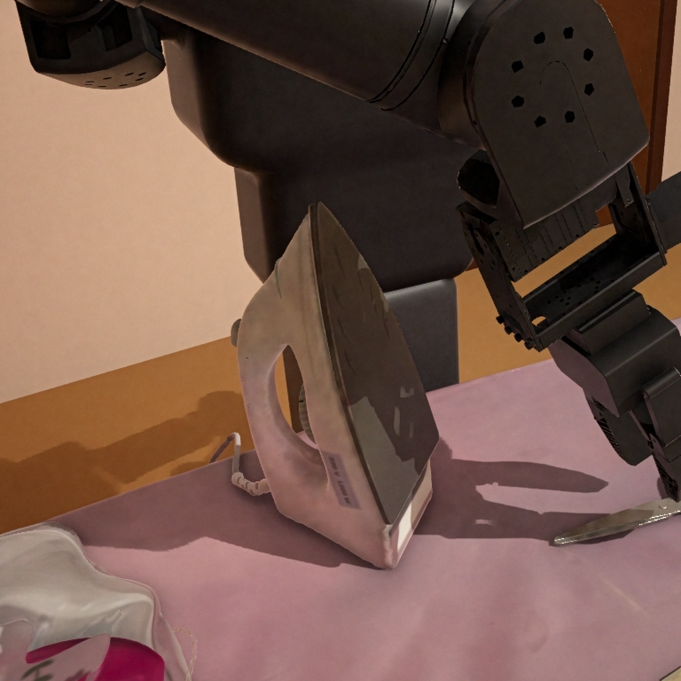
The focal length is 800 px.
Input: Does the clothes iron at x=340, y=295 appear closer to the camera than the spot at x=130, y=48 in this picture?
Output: yep
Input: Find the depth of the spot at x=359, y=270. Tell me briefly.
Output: I'd estimate 547 millimeters.
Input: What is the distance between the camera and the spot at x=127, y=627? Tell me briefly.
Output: I'd say 521 millimeters.
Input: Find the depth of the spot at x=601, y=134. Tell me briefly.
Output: I'd say 377 millimeters.
